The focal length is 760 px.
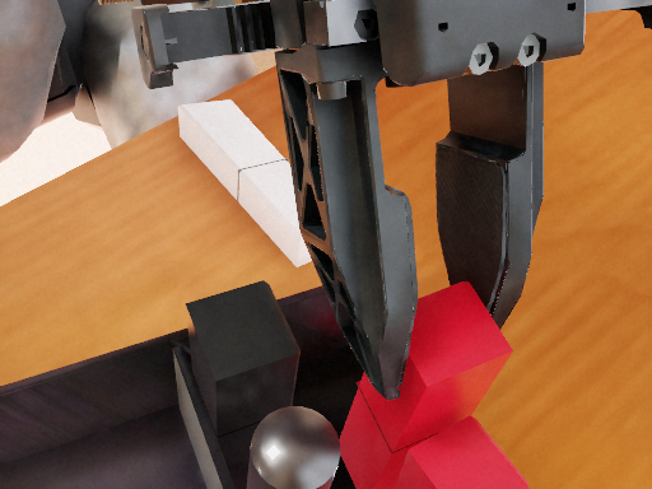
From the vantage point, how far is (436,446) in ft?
0.590

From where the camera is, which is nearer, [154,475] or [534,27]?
[534,27]

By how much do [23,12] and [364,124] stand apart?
26.7 centimetres

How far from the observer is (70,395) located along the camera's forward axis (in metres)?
0.222

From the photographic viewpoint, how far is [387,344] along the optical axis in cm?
15.8

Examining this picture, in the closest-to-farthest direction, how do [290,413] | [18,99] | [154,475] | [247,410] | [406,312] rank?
[406,312] < [290,413] < [247,410] < [154,475] < [18,99]

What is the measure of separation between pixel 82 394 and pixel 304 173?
11.3cm

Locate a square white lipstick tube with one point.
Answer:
(268, 190)

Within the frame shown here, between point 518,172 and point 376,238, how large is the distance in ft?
0.116

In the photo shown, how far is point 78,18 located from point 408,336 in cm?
32.6

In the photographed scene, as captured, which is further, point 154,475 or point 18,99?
point 18,99

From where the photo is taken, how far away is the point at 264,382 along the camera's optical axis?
202 millimetres

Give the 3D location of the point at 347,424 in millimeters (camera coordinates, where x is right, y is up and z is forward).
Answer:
(6, -51, 217)

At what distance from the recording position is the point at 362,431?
0.206m

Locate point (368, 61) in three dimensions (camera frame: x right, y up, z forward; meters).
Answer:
(0.008, 0.033, 0.136)

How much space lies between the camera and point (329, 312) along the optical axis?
0.817ft

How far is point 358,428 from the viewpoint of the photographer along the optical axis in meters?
0.209

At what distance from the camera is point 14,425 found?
0.729ft
